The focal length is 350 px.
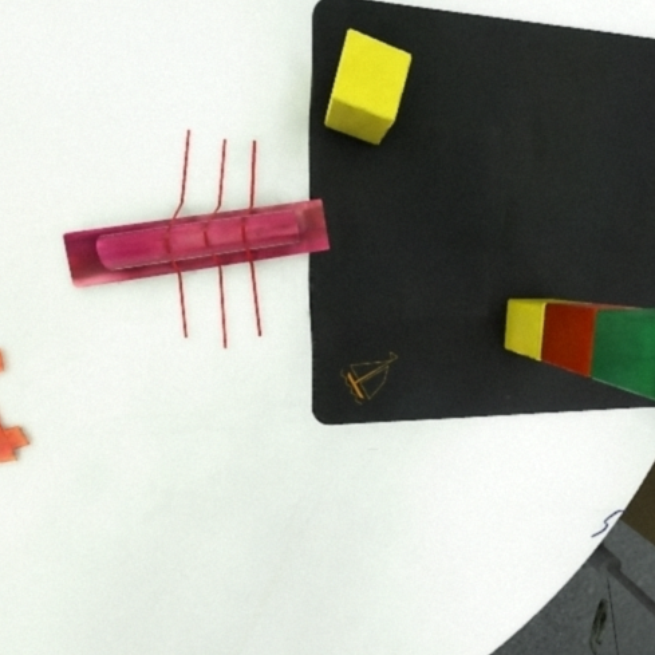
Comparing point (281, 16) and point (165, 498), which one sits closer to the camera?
point (281, 16)

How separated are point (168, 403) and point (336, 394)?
15.0 cm

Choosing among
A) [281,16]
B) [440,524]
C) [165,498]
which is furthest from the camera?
[440,524]

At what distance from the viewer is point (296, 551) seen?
354 mm

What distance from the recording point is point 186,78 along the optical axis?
27.6cm

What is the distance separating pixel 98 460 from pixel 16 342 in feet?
0.389

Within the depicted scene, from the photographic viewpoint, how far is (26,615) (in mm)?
334

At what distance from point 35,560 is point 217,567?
15.5cm

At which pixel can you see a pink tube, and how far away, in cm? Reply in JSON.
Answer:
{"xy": [162, 241], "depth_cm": 26.7}

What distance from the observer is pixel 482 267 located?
1.067 ft

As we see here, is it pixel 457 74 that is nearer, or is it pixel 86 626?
pixel 457 74

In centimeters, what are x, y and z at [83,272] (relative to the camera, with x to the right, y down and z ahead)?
(-19.7, -4.6, 29.0)

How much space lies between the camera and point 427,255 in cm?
31.8

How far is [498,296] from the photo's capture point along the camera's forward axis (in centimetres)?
33.2

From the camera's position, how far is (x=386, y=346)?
32.8 cm

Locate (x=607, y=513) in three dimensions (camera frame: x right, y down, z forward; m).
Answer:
(0.320, 0.210, 0.390)

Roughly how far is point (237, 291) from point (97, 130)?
16.3 cm

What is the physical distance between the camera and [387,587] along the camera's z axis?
37.3 cm

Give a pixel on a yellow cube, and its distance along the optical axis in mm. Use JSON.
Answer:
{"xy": [356, 89], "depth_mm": 241}
